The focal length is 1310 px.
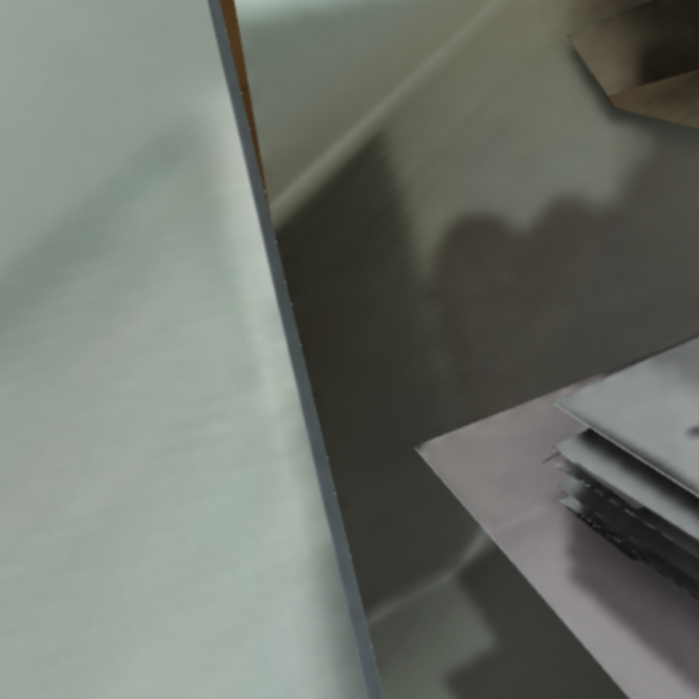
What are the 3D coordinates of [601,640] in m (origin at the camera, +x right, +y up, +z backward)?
(0.065, -0.075, -0.333)

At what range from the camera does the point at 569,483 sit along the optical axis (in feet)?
1.143

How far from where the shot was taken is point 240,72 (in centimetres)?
159.0

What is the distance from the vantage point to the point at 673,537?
313 mm

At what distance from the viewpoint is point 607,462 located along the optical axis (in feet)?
1.053

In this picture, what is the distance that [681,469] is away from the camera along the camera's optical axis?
30.6 cm

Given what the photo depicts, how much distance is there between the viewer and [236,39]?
5.310 ft

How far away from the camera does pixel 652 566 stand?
1.113 feet

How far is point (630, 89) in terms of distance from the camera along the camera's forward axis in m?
0.522

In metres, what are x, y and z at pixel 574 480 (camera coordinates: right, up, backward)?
(0.061, -0.035, -0.349)

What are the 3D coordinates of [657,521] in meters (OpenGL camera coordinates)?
(0.076, -0.042, -0.317)

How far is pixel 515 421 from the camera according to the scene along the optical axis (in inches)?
15.04
